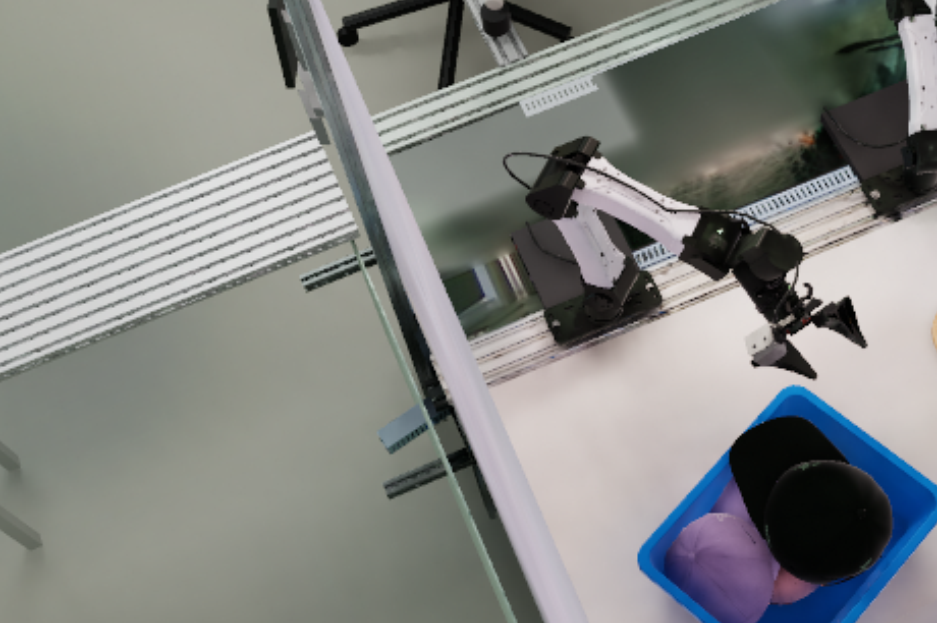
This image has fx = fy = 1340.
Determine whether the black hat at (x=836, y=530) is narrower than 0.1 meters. no
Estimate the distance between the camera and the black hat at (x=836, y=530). About 1.93 meters from the camera.
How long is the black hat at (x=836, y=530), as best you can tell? I'd put the black hat at (x=836, y=530) at 0.27 meters.
